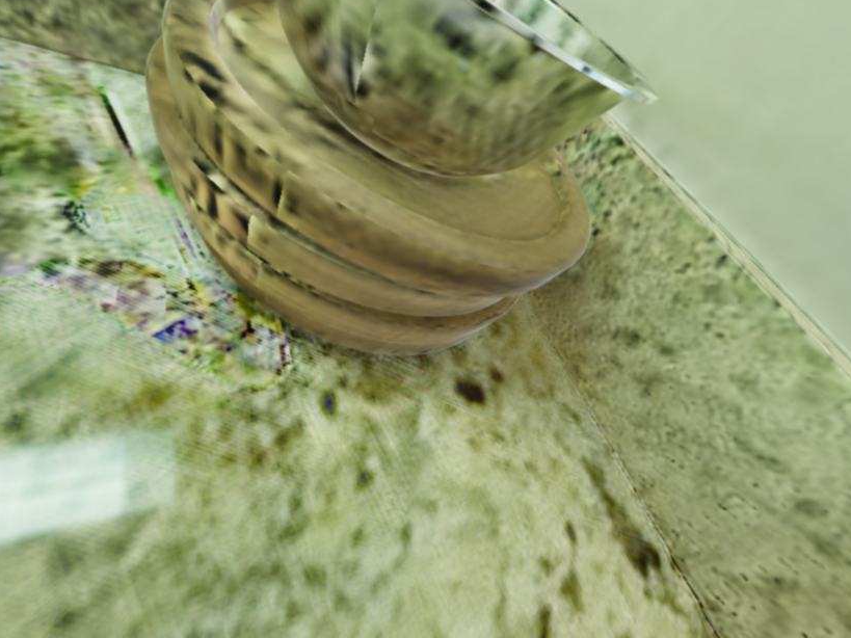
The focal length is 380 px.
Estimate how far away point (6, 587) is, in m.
0.09
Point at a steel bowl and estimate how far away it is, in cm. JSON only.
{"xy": [418, 40], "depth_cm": 8.5}
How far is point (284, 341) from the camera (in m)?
0.16
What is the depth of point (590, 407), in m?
0.22
